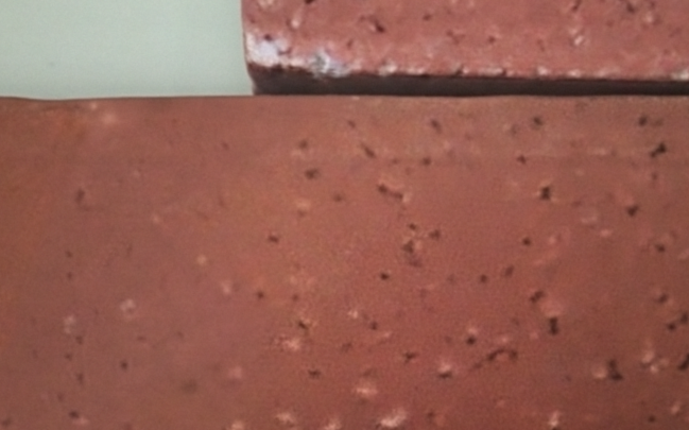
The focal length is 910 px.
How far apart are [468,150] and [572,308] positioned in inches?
1.04

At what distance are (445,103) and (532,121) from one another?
0.013 metres

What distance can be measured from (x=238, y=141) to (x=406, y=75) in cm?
2.6

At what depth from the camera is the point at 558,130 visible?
5.15 inches

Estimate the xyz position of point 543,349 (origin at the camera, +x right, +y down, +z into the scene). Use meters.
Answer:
(0.027, 0.019, 0.126)

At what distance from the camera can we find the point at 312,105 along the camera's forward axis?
0.131m

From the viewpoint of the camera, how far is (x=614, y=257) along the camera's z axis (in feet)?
0.420

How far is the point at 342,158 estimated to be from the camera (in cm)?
13.0

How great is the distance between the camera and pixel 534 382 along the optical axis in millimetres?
125

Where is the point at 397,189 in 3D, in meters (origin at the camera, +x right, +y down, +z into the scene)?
(0.007, -0.004, 0.129)

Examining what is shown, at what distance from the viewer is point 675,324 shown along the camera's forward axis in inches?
5.00

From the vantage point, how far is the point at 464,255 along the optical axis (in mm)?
128

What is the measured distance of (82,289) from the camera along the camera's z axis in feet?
0.414

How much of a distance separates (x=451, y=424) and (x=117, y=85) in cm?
10.0

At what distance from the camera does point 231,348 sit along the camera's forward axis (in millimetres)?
125

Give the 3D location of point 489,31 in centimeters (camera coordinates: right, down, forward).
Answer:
(2.1, -2.7, 13.3)
